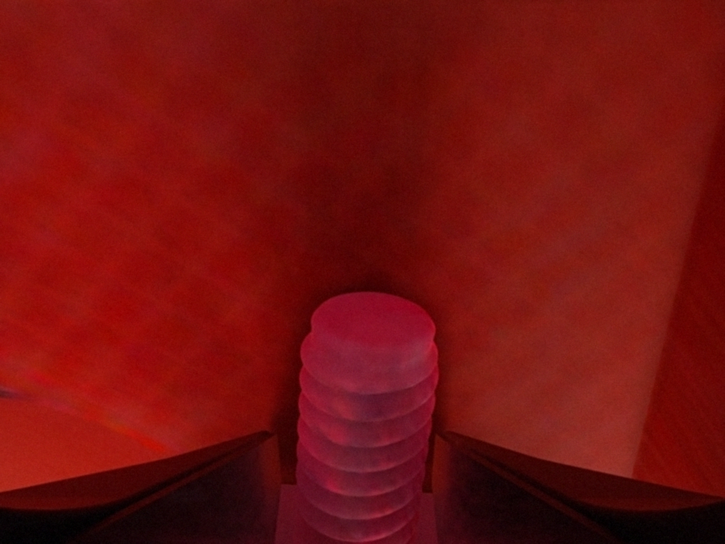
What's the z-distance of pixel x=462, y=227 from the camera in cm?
around 8.7 cm

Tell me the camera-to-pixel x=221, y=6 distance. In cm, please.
around 7.1 cm

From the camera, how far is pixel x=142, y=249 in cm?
around 9.0 cm

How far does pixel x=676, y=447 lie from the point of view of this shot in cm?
around 10.4 cm

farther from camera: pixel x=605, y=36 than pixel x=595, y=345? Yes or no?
no

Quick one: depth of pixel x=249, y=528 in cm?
around 8.4 cm

